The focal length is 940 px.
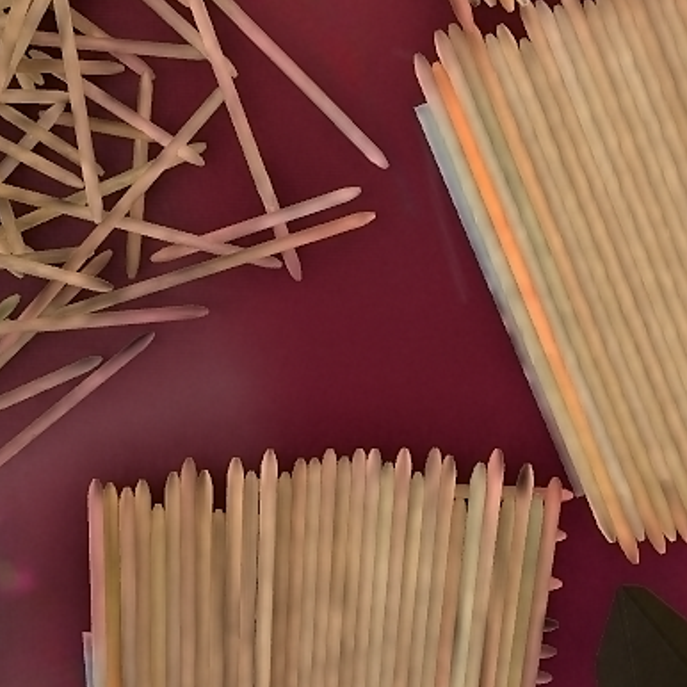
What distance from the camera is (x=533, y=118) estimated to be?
121 mm

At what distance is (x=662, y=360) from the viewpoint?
0.402ft

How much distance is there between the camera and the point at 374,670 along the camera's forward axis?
0.399 feet

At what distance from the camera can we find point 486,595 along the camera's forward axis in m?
0.122

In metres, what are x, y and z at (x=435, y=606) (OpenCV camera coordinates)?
(0.012, 0.035, 0.122)

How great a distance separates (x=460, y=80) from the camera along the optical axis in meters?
0.120

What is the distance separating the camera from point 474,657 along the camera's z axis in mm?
122

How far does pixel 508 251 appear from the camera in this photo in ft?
0.399

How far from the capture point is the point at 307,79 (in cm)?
12.0

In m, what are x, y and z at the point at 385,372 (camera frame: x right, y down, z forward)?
(0.006, 0.004, 0.124)

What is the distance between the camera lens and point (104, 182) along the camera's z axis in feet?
0.390

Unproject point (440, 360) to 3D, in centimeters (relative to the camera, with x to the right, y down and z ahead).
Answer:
(1.3, 0.2, 12.4)

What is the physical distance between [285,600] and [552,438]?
0.135 ft

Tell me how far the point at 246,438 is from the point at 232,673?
0.102ft
